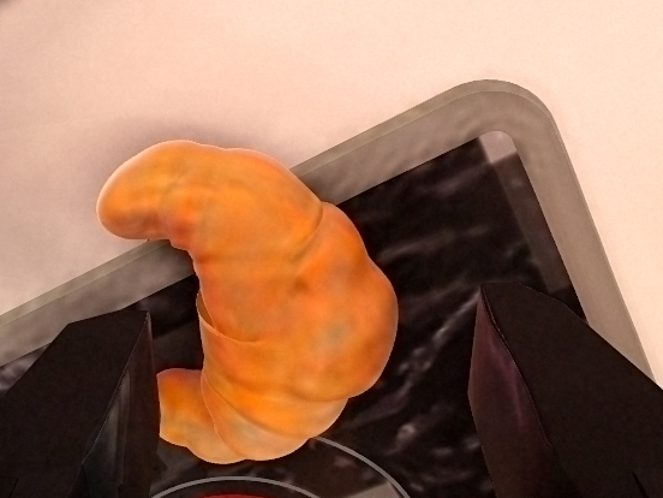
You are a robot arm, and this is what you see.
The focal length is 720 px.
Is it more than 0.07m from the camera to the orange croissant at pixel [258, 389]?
Yes.
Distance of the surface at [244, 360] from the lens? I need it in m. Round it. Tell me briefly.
That's 0.11m.
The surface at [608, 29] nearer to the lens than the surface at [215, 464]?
Yes.
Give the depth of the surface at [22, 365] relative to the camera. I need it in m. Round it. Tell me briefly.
I'd say 0.14m.
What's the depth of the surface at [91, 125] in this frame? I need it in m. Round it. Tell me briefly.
0.12m or so.
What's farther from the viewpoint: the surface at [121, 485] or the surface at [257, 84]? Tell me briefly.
The surface at [257, 84] lies farther out.
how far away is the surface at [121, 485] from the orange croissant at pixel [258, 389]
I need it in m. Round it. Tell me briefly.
0.03m
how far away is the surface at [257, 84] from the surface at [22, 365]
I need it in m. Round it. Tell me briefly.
Approximately 0.07m.
